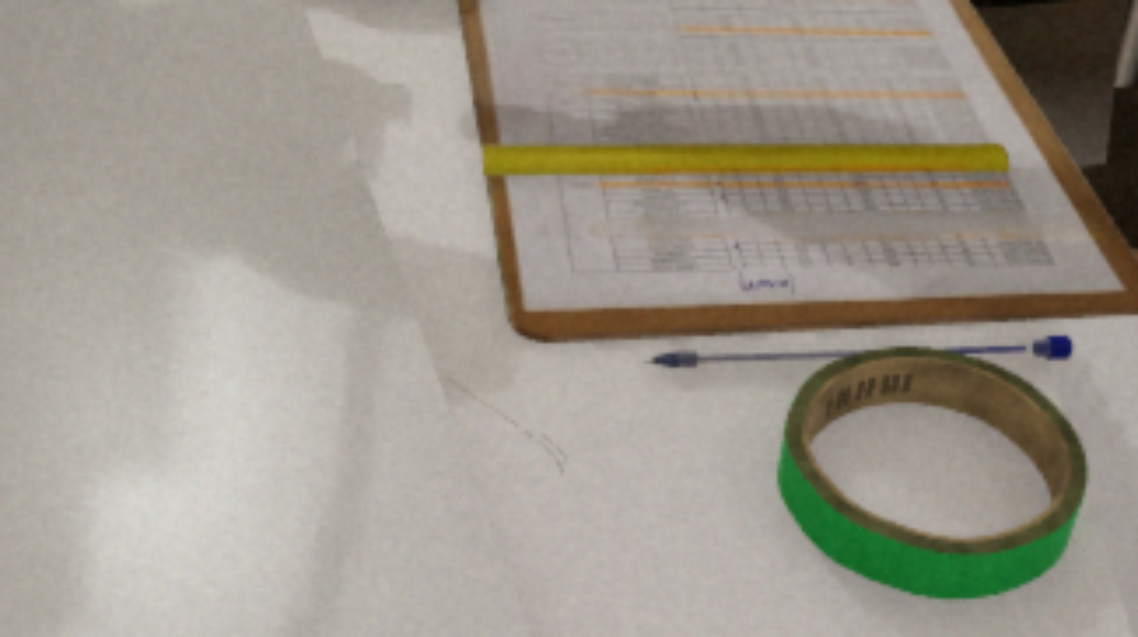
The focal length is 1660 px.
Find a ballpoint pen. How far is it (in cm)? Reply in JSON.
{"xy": [782, 358], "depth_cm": 52.8}
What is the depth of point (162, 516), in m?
0.424
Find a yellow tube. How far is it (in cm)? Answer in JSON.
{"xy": [901, 159], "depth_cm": 63.1}
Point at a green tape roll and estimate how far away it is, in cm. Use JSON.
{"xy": [971, 568], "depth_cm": 45.6}
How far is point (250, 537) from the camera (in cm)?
42.2
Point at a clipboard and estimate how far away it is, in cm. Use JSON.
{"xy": [852, 22], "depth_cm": 72.4}
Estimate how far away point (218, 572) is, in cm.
41.2
